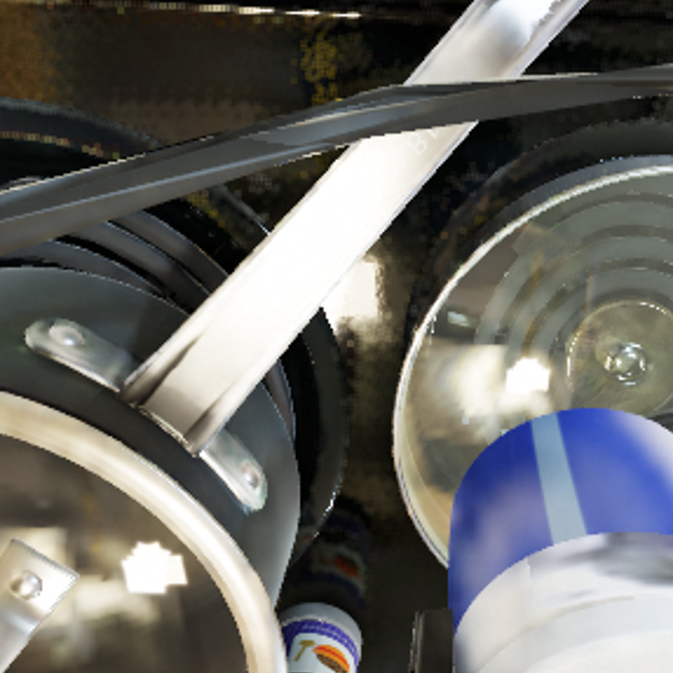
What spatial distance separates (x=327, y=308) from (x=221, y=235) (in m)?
0.048

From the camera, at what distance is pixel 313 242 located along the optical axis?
0.225 m

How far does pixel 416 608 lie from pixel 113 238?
0.210 meters

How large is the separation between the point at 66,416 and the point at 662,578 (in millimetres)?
161

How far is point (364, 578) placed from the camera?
1.271 ft

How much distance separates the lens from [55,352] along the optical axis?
10.05 inches

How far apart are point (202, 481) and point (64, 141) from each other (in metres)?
0.147

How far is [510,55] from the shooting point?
0.672ft

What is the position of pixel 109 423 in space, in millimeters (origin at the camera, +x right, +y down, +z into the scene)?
(-61, 26, 244)

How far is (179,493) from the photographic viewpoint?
22.8 centimetres

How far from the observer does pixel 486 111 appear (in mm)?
114

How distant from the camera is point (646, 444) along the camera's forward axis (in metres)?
0.165

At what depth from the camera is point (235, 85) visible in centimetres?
32.7

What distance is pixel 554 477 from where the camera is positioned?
155 millimetres

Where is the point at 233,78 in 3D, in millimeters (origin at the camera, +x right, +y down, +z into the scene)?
(-33, -89, 326)

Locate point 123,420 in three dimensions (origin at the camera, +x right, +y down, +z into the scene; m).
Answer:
(-0.058, 0.025, 0.249)
